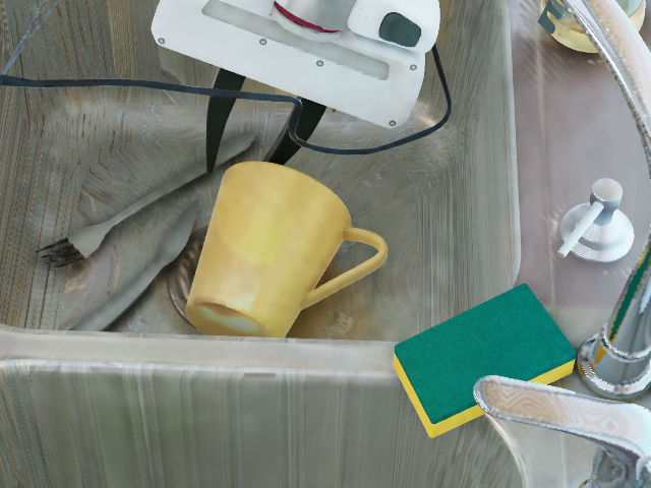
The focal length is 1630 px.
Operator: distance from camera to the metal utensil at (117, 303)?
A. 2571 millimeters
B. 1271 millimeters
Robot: B
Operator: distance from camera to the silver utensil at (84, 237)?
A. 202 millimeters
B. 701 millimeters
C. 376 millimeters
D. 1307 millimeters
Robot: D
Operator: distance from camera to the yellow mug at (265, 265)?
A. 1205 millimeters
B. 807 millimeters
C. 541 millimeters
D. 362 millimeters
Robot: A
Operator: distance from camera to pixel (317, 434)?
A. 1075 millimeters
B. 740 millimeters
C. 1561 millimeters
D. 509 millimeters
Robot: A
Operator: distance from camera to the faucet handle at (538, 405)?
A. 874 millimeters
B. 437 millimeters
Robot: A
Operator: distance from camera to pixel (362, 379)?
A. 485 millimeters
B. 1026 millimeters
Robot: B
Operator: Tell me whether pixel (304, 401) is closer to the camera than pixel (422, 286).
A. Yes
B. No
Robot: A
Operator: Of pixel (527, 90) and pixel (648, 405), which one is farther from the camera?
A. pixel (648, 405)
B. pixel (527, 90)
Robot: B
